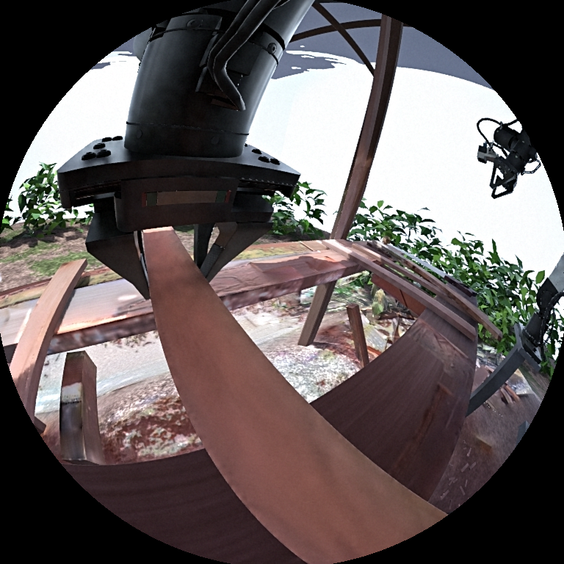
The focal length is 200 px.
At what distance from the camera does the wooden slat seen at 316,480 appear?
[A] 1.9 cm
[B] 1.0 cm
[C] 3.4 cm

[C] 3.4 cm

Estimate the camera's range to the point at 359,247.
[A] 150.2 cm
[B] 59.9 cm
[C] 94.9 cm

[B] 59.9 cm

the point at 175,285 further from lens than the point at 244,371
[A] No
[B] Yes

[B] Yes

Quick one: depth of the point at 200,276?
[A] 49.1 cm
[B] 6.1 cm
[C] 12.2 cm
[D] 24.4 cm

[C] 12.2 cm

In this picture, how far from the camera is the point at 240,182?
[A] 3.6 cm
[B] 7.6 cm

[B] 7.6 cm

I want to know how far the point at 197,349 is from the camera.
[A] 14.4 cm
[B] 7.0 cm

[B] 7.0 cm

